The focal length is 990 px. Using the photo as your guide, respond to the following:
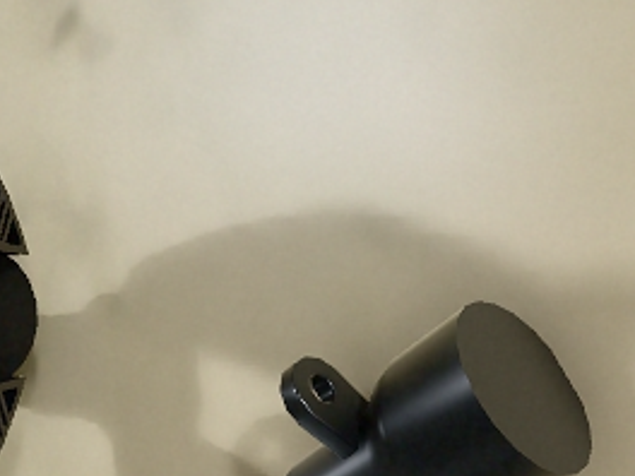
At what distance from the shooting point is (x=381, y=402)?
13.1 centimetres

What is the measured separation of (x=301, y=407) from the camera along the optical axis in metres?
0.135

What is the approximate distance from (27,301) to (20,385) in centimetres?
1.6

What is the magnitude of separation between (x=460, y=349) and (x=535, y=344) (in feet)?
0.064

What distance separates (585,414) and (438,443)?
0.026 metres

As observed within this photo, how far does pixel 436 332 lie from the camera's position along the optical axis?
13.1cm

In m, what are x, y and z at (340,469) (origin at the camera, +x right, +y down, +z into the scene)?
(0.003, 0.033, 0.138)

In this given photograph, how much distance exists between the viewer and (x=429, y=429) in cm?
12.4

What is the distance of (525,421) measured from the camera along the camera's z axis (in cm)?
12.4

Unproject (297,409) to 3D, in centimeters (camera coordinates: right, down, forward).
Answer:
(-0.3, 2.4, 13.6)

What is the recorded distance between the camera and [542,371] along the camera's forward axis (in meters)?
0.135

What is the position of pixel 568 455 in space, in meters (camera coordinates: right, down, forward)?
(0.033, 0.028, 0.127)

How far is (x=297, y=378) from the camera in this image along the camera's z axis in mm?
137

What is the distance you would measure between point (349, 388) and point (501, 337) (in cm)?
2.4

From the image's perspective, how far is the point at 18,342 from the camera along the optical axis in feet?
0.599

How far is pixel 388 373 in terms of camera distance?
0.440 ft
